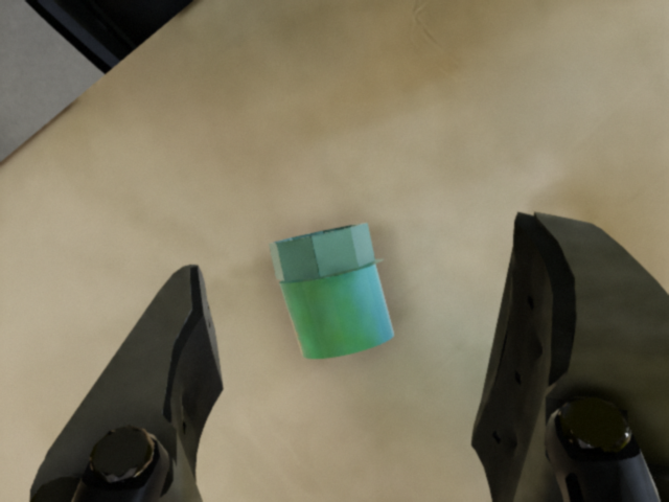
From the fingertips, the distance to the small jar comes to 4.0cm.
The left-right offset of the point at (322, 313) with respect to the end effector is 0.6cm to the left.
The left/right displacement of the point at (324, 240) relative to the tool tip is 0.6cm to the left.
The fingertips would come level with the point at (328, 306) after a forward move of 2.2cm.
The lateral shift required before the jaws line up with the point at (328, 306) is 0.5cm to the left.
